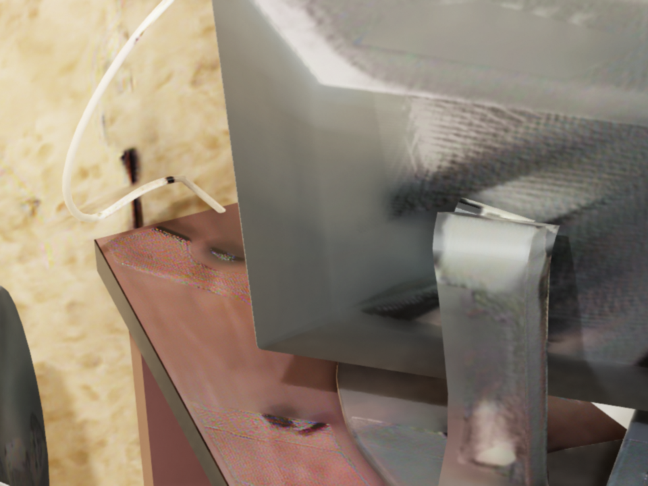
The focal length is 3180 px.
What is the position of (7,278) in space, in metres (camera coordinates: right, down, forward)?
(-0.224, 0.025, 2.249)

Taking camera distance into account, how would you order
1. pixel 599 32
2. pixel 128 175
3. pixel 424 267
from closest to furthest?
1. pixel 599 32
2. pixel 424 267
3. pixel 128 175

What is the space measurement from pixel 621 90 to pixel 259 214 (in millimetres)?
279

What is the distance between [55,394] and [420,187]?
53.8 cm

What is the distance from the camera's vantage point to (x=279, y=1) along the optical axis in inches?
72.57

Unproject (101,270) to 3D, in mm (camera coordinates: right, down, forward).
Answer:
(-157, 19, 2246)

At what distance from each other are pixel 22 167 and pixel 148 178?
0.097 m

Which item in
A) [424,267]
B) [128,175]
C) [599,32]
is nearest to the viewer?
[599,32]

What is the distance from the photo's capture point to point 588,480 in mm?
1990

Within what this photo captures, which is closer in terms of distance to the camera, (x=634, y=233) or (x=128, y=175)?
(x=634, y=233)

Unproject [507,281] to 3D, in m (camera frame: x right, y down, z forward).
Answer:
(0.105, 0.022, 1.825)

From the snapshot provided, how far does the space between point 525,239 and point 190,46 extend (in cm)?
45.4

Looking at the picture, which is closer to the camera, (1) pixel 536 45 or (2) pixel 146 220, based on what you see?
(1) pixel 536 45

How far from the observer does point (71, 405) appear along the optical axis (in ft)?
7.648

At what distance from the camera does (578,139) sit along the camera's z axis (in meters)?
1.805

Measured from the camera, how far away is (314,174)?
1.892 m

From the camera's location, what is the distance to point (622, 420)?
2049 millimetres

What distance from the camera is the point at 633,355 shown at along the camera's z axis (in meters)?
1.891

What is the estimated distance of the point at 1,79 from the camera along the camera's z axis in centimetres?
215.9

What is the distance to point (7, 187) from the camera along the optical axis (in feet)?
7.243

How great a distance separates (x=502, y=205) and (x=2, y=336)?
1.431ft

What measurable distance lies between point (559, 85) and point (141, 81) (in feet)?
1.591

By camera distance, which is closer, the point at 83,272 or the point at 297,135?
the point at 297,135
